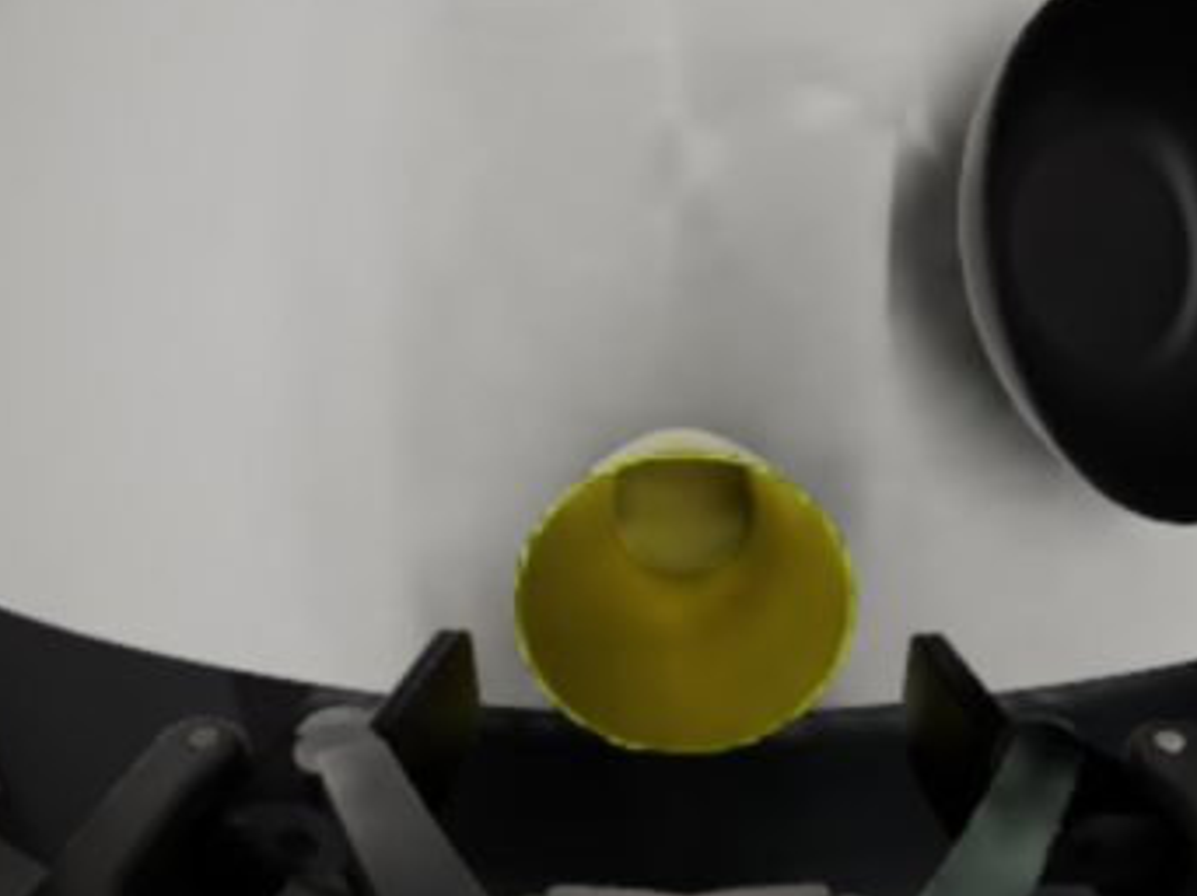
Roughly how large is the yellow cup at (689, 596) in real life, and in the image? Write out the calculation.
Physical size ≈ 7.8 cm
Edges: (569, 717), (799, 487)
Apparent size = √((799 - 569)² + (717 - 487)²) = 325 px
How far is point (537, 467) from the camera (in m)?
0.226
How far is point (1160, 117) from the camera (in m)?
0.190
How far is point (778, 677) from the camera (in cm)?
16.2
